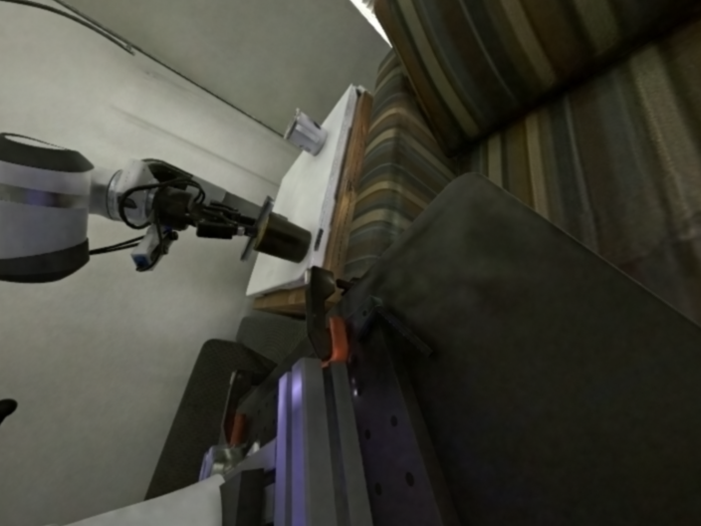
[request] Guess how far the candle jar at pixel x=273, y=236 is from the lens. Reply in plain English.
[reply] Its depth is about 47.4 cm.
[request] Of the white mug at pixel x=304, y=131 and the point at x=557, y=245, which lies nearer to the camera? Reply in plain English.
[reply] Closer: the point at x=557, y=245
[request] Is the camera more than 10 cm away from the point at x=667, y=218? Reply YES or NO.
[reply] YES
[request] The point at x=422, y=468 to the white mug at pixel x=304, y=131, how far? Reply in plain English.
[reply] The distance is about 73.2 cm.
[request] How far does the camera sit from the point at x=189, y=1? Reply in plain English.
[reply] 87.9 cm or so.
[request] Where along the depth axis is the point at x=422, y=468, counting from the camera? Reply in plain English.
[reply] 11.2 cm or so.
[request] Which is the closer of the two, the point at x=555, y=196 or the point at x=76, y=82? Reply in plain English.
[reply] It looks like the point at x=555, y=196 is nearer.
